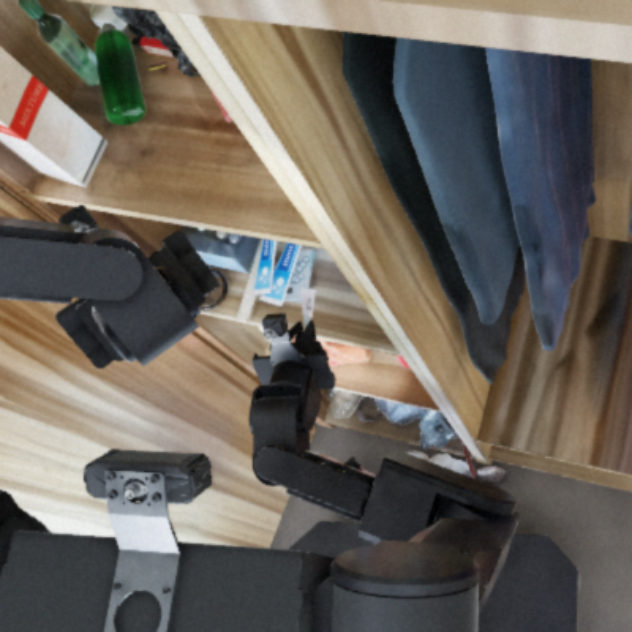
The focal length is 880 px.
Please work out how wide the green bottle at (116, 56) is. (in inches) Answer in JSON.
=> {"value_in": 1.7}
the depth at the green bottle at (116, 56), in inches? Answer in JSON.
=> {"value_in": 40.4}
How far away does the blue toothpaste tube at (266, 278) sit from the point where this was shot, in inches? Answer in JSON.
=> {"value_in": 53.5}
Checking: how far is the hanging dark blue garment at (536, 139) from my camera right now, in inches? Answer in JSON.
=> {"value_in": 35.5}
